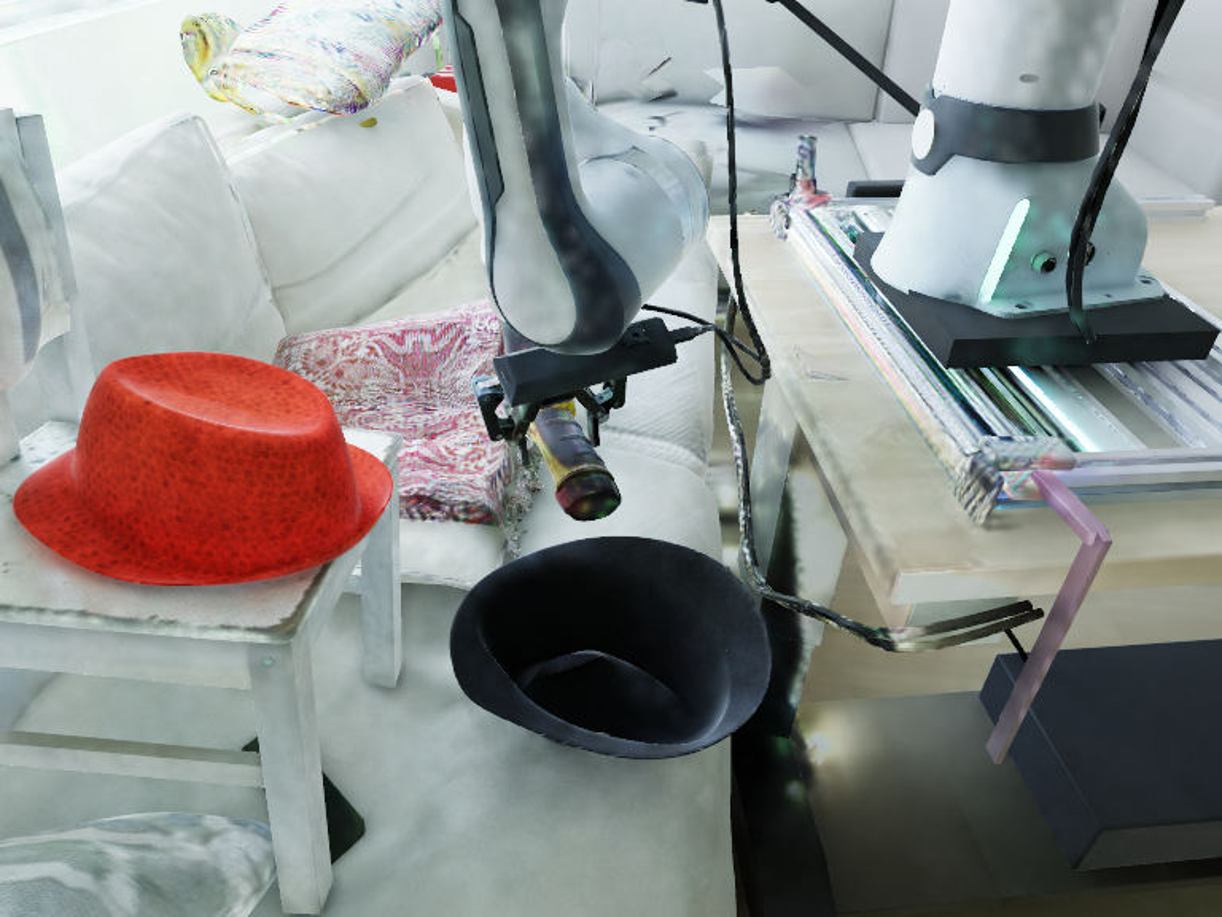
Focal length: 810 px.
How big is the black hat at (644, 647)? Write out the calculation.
True size: about 26.7 cm
Opposite edges: (448, 647), (769, 647)
Apparent size = 769 - 448 = 321 px
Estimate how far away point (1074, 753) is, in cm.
93.2
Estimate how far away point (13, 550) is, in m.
0.533
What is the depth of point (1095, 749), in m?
0.938
